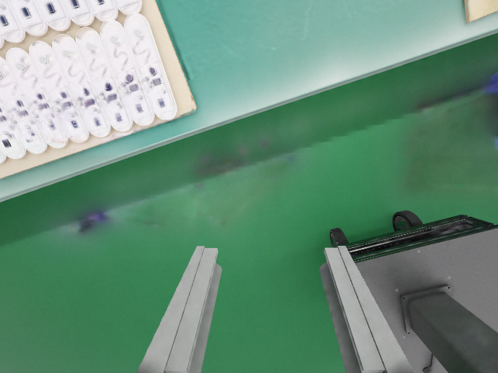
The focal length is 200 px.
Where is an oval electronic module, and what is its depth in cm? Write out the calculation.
Pixel: (117, 40)
Edge pixels: (115, 77), (138, 68)
Apparent size = √((138 - 115)² + (77 - 68)²) = 25 px
Real size ≈ 3.6 cm
Distance = focal length · real size / apparent size = 200 · 3.6 / 25 = 28.8 cm
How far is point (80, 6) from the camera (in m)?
0.271
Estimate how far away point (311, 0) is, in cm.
28.1
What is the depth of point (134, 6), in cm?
27.3
